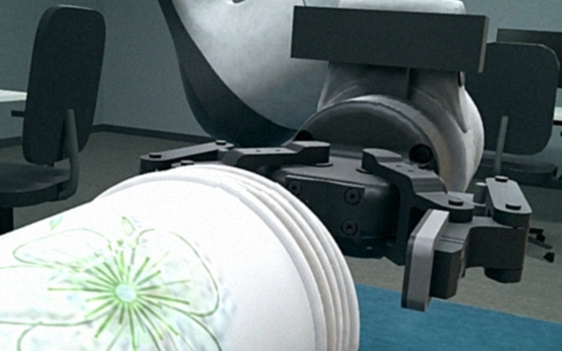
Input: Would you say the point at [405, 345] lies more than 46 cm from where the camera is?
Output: yes
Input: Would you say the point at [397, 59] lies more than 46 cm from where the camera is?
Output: no
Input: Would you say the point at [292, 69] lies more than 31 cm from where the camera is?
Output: yes
